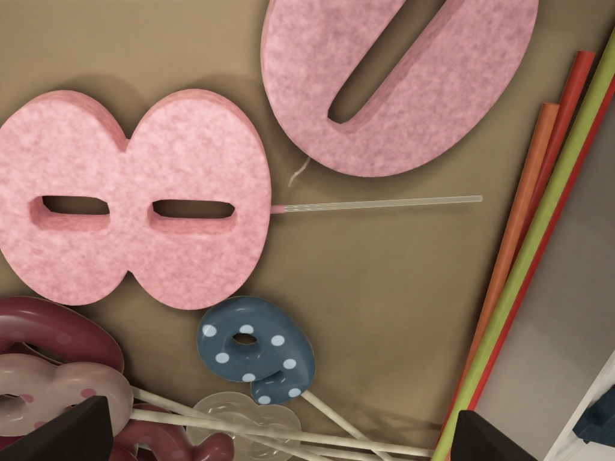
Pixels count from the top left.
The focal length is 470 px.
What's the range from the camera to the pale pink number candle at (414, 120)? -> 12.8 cm
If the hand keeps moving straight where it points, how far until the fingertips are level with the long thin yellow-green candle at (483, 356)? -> 6.6 cm
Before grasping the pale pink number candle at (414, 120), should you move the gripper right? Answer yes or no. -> Yes
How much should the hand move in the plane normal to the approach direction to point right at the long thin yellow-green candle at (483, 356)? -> 7.1 cm right, 3.2 cm down
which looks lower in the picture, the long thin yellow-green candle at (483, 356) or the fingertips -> The fingertips
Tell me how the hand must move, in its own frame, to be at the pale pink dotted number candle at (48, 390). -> 7.2 cm left, 1.8 cm down, 3.1 cm forward
